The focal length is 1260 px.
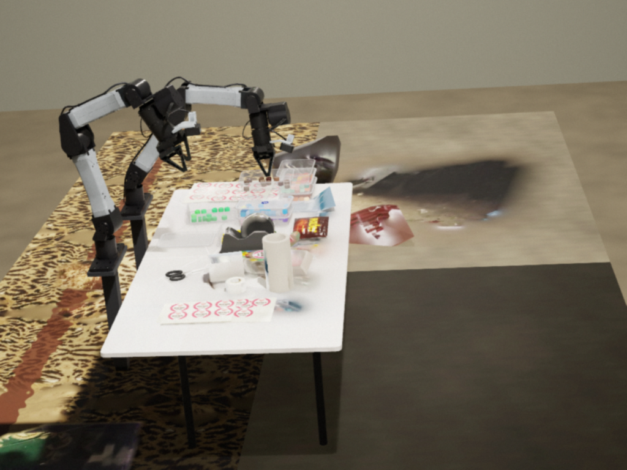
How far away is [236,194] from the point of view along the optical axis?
4259mm

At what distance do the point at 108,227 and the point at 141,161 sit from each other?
0.476 metres

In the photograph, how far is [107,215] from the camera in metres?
3.675

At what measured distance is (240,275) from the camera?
356.6cm

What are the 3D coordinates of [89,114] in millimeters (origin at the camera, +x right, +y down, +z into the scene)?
(-636, -342, 3577)

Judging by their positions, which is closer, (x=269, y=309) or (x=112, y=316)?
(x=269, y=309)

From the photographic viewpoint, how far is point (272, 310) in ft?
11.079

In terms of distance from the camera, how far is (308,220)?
3.954 metres

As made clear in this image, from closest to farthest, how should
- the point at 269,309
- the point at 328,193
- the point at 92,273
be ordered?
the point at 269,309, the point at 92,273, the point at 328,193

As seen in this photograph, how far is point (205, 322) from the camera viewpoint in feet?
10.925

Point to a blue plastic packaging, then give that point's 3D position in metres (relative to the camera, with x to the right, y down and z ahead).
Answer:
(325,203), at (0.039, -0.102, 4.068)

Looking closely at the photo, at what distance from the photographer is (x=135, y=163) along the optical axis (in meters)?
4.109

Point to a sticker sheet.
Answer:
(263, 308)

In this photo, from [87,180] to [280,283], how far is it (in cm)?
66.4

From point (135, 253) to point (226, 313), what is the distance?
95.2 centimetres

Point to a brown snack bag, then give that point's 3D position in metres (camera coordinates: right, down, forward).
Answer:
(303,227), at (-0.031, -0.024, 3.900)

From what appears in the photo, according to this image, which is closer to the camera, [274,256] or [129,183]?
[274,256]

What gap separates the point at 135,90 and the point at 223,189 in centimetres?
87.9

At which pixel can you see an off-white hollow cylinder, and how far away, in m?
(279, 276), 3.467 m

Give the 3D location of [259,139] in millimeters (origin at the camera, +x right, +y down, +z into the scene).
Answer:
(-170, -303, 4002)

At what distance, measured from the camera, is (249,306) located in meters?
3.409
